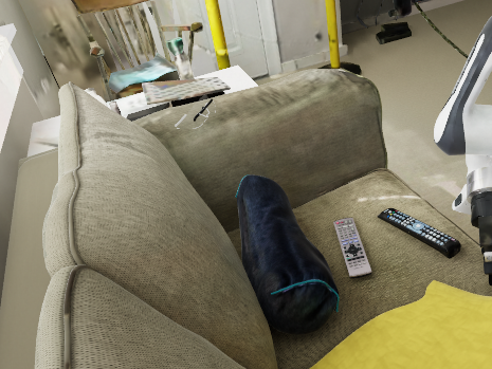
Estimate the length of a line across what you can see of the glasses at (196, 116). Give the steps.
True size ≈ 10.4 cm
Opposite edges: (184, 128), (212, 101)
Size in the image = √((212 - 184)² + (128 - 101)²) = 39 px
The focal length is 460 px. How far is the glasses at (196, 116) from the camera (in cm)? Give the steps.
Distance = focal length · true size / size in the image = 460 · 10.4 / 39 = 122.7 cm
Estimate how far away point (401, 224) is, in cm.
106.6
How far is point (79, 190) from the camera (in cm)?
68.2
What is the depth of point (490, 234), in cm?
83.6
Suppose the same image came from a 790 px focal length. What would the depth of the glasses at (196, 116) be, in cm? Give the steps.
Distance = focal length · true size / size in the image = 790 · 10.4 / 39 = 210.7 cm
